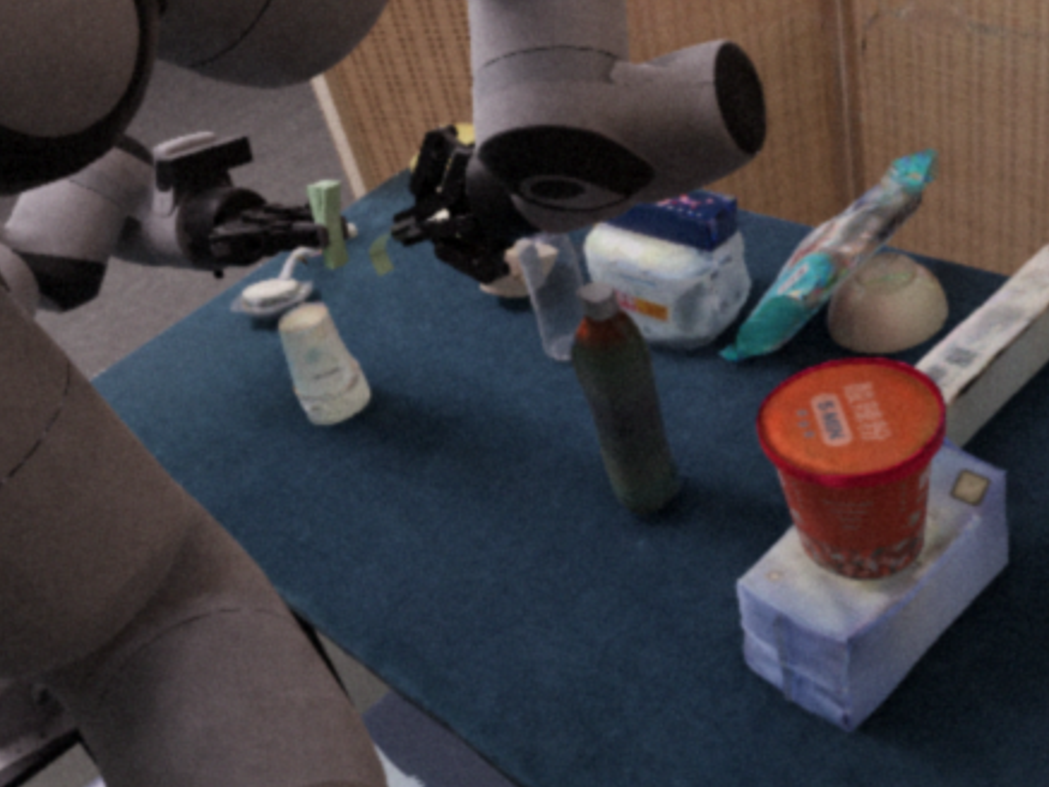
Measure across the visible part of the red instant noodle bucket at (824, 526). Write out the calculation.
True span ≈ 8.7 cm
Edges: (794, 524), (926, 520)
Span in pixels = √((926 - 794)² + (524 - 520)²) = 132 px
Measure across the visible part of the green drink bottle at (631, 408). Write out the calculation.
True span ≈ 6.0 cm
Edges: (593, 421), (659, 400)
Span in pixels = √((659 - 593)² + (421 - 400)²) = 69 px
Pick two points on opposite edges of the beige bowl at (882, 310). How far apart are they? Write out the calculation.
True span ≈ 10.9 cm
Edges: (849, 347), (928, 268)
Span in pixels = √((928 - 849)² + (347 - 268)²) = 112 px
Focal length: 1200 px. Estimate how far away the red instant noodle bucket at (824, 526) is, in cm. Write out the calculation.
Distance = focal length × true span / span in pixels = 1200 × 8.7 / 132 = 79.1 cm
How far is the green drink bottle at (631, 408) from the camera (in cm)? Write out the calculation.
Distance = focal length × true span / span in pixels = 1200 × 6.0 / 69 = 104.3 cm
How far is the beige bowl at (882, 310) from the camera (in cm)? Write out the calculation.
Distance = focal length × true span / span in pixels = 1200 × 10.9 / 112 = 116.8 cm
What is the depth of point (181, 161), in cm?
110.2
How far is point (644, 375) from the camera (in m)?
0.974
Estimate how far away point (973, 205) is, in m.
2.026
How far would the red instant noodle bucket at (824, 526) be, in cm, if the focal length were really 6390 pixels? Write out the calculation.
Distance = focal length × true span / span in pixels = 6390 × 8.7 / 132 = 421.2 cm
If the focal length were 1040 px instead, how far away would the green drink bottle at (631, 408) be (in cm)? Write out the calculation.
Distance = focal length × true span / span in pixels = 1040 × 6.0 / 69 = 90.4 cm
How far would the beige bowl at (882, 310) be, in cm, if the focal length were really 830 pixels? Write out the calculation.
Distance = focal length × true span / span in pixels = 830 × 10.9 / 112 = 80.8 cm
